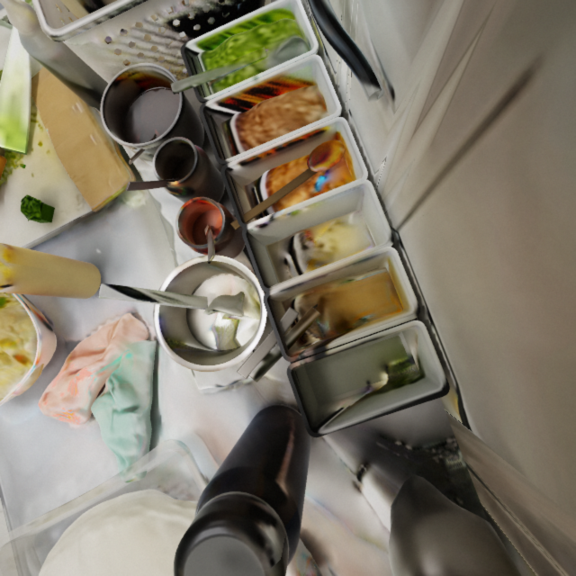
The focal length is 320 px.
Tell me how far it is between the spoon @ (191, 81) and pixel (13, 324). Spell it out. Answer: three hundred sixty-eight millimetres
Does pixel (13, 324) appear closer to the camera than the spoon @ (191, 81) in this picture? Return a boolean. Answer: false
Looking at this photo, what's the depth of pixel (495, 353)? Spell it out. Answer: two hundred three millimetres
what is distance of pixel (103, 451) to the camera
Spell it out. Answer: four hundred thirty-two millimetres
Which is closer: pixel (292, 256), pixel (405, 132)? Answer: pixel (405, 132)
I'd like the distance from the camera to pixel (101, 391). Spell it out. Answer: four hundred thirty-eight millimetres
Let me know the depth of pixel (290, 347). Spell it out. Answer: three hundred twenty-six millimetres
